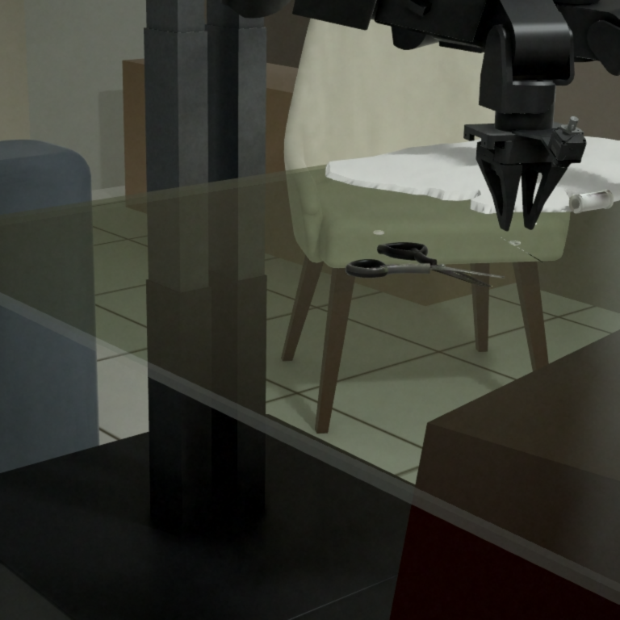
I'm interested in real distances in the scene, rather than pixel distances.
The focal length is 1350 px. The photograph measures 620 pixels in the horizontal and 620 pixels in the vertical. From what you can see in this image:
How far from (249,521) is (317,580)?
190 millimetres

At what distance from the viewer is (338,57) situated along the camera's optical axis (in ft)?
10.165

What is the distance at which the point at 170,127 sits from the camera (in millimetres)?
1704

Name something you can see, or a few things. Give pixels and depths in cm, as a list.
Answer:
- white thread spool [586,201]: 148.1 cm
- black handled scissors [400,249]: 128.8 cm
- white cloth [391,170]: 163.6 cm

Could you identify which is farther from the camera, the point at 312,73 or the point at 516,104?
the point at 312,73

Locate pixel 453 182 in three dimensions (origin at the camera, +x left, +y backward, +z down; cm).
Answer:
(-16.8, -158.3, -15.0)

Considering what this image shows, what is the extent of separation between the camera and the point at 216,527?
188.5 centimetres

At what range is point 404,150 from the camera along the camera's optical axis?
178.6 cm

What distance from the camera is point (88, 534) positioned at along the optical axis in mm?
1860

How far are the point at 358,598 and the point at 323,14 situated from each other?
776 millimetres

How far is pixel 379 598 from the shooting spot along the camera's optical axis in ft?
5.748

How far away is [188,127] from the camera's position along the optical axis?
5.579ft

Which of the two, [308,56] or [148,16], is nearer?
[148,16]

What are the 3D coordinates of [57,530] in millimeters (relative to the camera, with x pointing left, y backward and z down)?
(350, -1867, 306)

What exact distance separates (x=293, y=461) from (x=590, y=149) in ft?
2.232

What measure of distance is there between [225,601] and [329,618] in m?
0.133

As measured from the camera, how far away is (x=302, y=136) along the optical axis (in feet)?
9.960

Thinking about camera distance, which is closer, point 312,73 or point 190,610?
point 190,610
